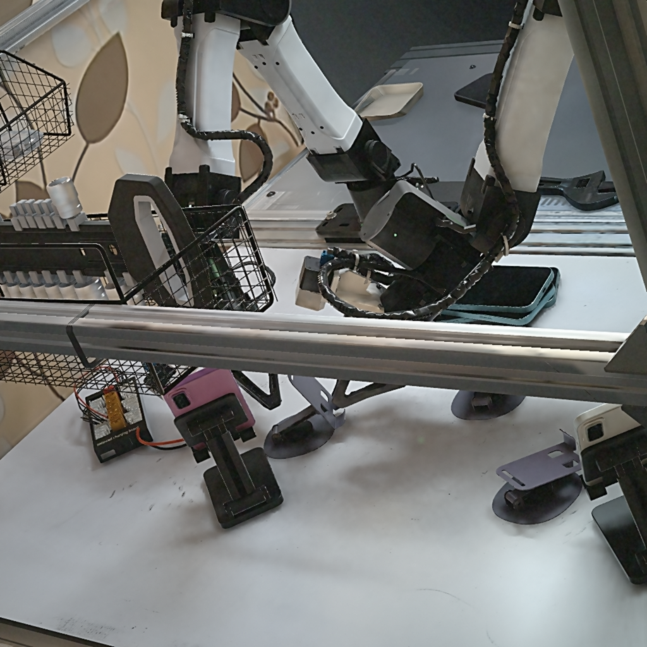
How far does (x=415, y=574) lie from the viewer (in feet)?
4.91

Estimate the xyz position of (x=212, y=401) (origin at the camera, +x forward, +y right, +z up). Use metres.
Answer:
(1.645, -0.112, -0.079)

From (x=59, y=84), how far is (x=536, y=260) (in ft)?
1.94

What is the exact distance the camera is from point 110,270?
118.9cm

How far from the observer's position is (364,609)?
1.48m

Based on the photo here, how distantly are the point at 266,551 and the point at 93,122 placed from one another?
2.520 feet

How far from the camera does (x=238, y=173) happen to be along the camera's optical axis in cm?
235.9

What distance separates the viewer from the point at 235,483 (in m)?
1.66

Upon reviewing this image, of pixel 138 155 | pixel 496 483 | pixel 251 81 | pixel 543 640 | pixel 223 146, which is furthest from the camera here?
pixel 251 81

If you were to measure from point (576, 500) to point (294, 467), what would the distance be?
342mm

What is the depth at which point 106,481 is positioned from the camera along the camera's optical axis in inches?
72.16

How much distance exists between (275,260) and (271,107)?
33.9 centimetres

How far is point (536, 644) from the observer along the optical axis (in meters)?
1.36

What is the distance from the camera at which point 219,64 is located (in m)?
1.82

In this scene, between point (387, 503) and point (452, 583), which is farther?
point (387, 503)

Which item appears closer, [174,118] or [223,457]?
[223,457]

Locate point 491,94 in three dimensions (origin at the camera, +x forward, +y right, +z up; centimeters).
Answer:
(159.7, 16.5, 22.5)

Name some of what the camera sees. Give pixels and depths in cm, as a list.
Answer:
- black wire basket (50, 74): 187.1 cm
- black phone stand (255, 492): 166.1 cm
- grey phone stand (314, 433): 176.1 cm
- beige tray (376, 108): 248.1 cm
